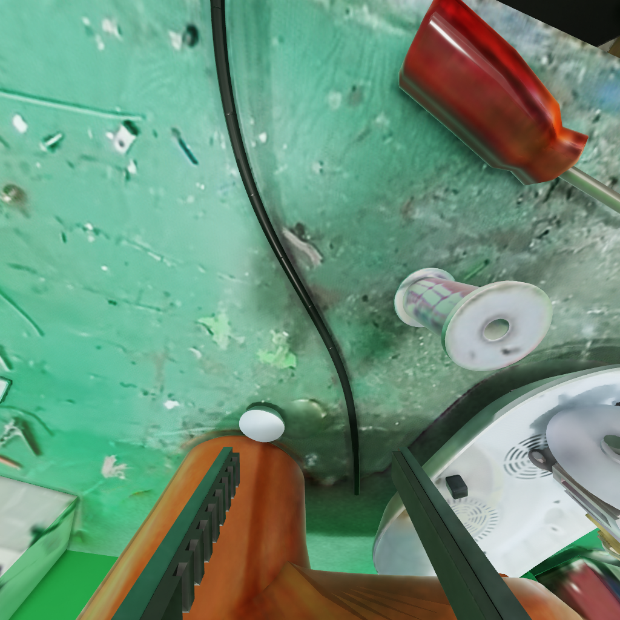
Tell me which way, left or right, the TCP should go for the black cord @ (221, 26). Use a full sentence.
Aligning the TCP with the black cord @ (221, 26) requires a shift to the left.
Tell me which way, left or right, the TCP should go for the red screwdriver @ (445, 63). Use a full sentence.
Aligning the TCP with the red screwdriver @ (445, 63) requires a shift to the right.
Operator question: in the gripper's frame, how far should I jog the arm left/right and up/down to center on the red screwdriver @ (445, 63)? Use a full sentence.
To line the gripper up with the red screwdriver @ (445, 63) in its own frame, it should move 53 mm right and 162 mm up.
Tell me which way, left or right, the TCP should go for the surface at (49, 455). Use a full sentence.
Aligning the TCP with the surface at (49, 455) requires a shift to the left.
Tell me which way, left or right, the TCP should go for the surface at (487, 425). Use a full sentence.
Aligning the TCP with the surface at (487, 425) requires a shift to the right.
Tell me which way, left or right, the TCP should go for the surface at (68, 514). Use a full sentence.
Aligning the TCP with the surface at (68, 514) requires a shift to the left.
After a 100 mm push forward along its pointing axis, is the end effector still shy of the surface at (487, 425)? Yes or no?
No
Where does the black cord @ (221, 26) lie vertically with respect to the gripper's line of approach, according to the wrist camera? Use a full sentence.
In the end effector frame, the vertical misalignment between the approach axis and the black cord @ (221, 26) is 190 mm up.
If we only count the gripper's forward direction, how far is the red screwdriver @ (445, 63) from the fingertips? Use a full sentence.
The remaining forward travel before the fingers are even with the red screwdriver @ (445, 63) is 8 mm.
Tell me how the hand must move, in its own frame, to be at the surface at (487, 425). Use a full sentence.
Measured from the fingertips in the gripper's frame, the surface at (487, 425) lies 123 mm right, 23 mm down and 56 mm forward.
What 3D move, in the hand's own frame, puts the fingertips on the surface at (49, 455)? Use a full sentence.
The hand-frame displacement from the fingertips to the surface at (49, 455) is 286 mm left, 102 mm down and 122 mm forward.
